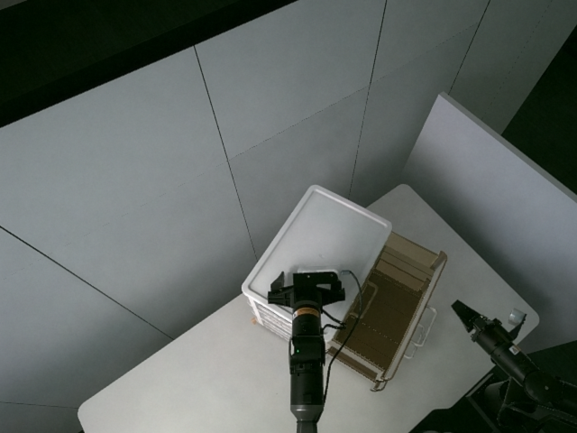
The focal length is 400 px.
The distance from the camera to the point at (37, 372) is 110.7 cm.
Weighing the point at (375, 196) against the point at (455, 193) for camera distance, the nearer is the point at (455, 193).
Of the point at (510, 4) and the point at (202, 59), the camera is farther from the point at (510, 4).
Looking at the point at (428, 384) and the point at (136, 61), the one further back is the point at (428, 384).
The distance from the point at (455, 193) to the point at (202, 59) is 99.7 cm.
